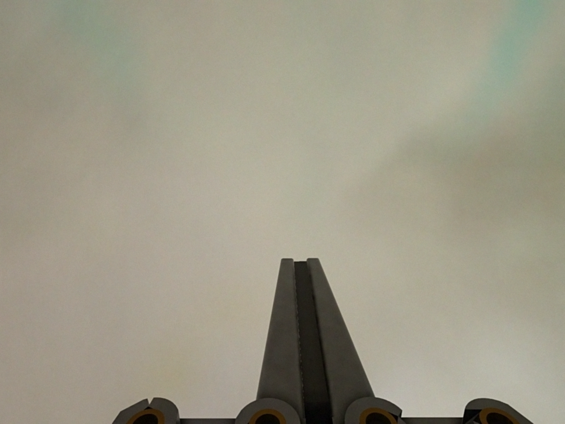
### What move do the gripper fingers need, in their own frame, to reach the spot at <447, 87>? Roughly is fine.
19 cm right, 8 cm up, 32 cm forward

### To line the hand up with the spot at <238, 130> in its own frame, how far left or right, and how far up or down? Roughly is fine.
7 cm left, 3 cm up

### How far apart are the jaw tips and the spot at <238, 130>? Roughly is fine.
44 cm

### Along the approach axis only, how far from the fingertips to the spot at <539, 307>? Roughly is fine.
18 cm

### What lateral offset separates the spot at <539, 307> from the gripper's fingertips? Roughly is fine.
25 cm right

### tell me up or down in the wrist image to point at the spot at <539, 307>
Down

